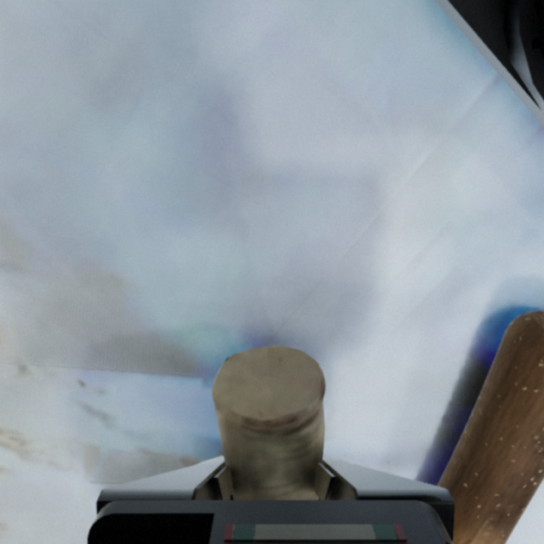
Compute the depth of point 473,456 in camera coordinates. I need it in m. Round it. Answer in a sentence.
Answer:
That's 0.19 m.
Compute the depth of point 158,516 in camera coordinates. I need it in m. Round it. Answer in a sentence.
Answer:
That's 0.12 m.
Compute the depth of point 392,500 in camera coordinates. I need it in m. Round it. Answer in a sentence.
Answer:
That's 0.12 m.
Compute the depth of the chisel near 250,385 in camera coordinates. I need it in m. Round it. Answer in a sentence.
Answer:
That's 0.15 m.
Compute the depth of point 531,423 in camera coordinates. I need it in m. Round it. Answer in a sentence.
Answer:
That's 0.17 m.
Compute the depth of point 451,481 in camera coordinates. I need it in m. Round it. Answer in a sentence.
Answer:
That's 0.20 m.
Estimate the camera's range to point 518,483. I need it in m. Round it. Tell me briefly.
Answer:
Somewhere near 0.18 m.
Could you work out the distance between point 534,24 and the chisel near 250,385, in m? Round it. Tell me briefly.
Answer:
Best guess: 0.10 m.
